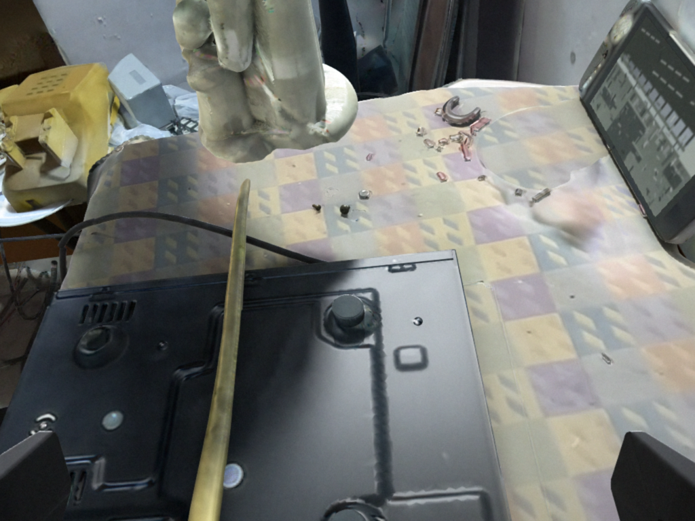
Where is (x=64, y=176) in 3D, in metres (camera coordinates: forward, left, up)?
(0.827, 0.390, 0.117)

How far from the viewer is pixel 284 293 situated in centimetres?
29.7

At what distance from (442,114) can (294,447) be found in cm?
27.2

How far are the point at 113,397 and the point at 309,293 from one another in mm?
100

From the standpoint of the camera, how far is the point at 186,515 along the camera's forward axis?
8.99 inches

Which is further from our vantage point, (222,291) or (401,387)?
(222,291)

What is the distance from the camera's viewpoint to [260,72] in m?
0.260

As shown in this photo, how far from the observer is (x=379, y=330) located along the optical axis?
27.6 cm

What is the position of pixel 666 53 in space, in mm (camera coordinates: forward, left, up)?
(344, -183, 119)

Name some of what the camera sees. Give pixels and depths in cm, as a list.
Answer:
- black power cord (71, 233): 37.9 cm
- paintbrush (208, 493): 22.5 cm
- grey case (150, 93): 86.8 cm
- white statue (250, 116): 28.0 cm

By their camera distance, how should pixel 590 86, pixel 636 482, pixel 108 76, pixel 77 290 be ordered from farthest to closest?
pixel 108 76 > pixel 590 86 > pixel 77 290 > pixel 636 482

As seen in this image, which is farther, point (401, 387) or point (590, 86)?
point (590, 86)

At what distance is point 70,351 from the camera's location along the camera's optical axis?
286 mm

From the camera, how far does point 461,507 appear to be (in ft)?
0.721

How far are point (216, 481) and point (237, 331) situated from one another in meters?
0.072

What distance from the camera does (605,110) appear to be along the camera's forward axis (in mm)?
390

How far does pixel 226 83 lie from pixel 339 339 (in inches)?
4.88

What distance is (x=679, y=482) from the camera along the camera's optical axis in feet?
0.290
